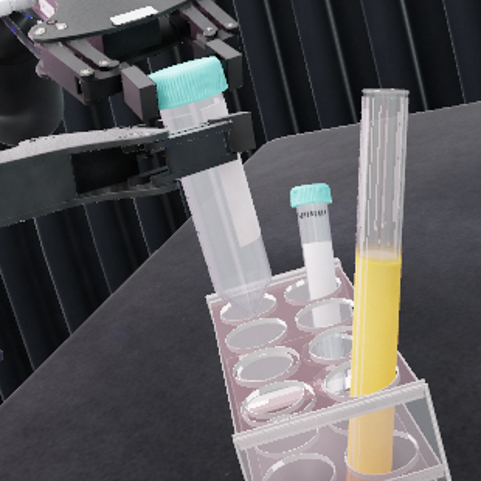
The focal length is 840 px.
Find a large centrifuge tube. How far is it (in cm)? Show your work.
Location: (239, 227)
Endpoints: (202, 247), (260, 231)
Span in pixels = √((260 − 202)² + (247 − 231)²) = 60 px
Actual span ≈ 2.6 cm
Distance from the camera = focal length × actual span / span in pixels = 840 × 2.6 / 60 = 36.4 cm
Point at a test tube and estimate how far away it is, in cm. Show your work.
Location: (371, 376)
Endpoints: (355, 242), (401, 244)
Span in pixels = √((401 − 355)² + (244 − 242)²) = 46 px
Actual span ≈ 1.8 cm
Distance from the camera = focal length × actual span / span in pixels = 840 × 1.8 / 46 = 32.9 cm
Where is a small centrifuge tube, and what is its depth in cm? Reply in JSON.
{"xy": [314, 219], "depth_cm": 45.0}
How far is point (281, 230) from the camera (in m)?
0.776
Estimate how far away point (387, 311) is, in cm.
33.5
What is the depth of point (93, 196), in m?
0.299
